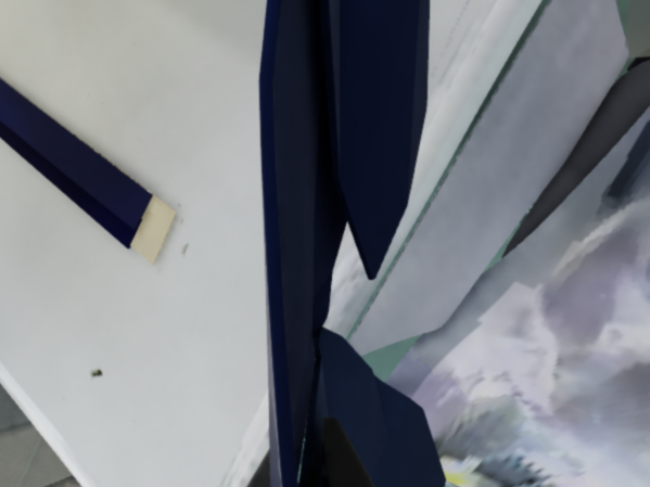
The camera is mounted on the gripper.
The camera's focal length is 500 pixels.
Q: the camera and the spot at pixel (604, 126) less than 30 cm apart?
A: no
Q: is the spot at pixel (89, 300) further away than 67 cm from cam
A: no
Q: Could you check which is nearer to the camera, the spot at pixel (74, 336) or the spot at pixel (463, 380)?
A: the spot at pixel (74, 336)
